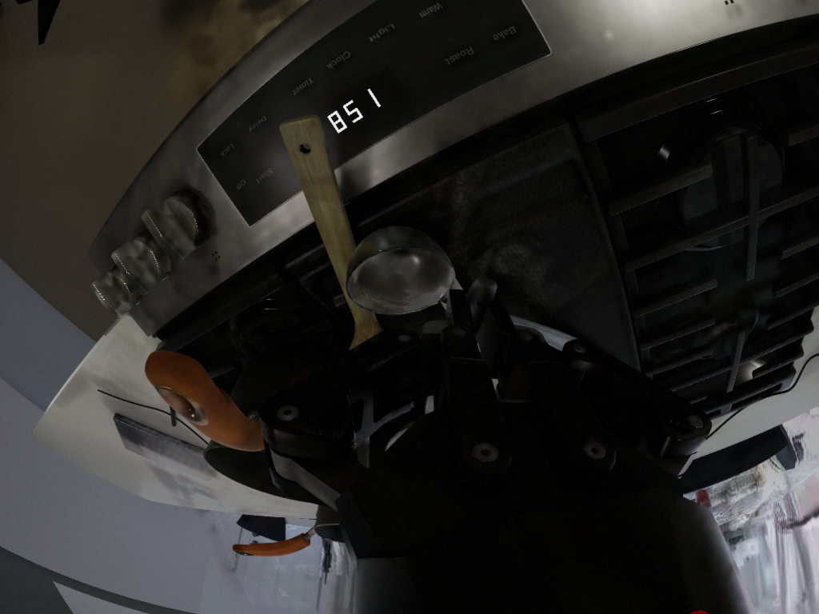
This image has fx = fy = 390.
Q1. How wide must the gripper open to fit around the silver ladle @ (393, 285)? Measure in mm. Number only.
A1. 70

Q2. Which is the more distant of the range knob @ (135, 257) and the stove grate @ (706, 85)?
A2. range knob

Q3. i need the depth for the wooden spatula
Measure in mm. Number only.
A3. 225

